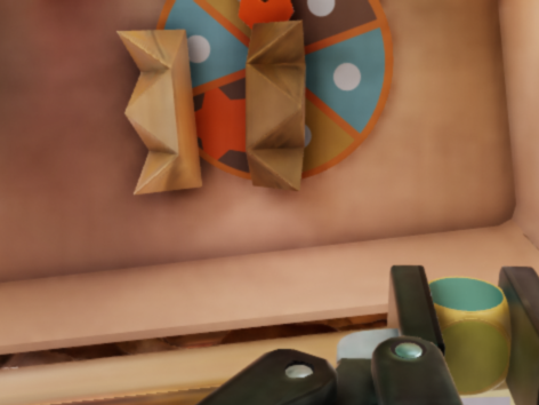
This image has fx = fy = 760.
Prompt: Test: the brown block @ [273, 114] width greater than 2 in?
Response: No.

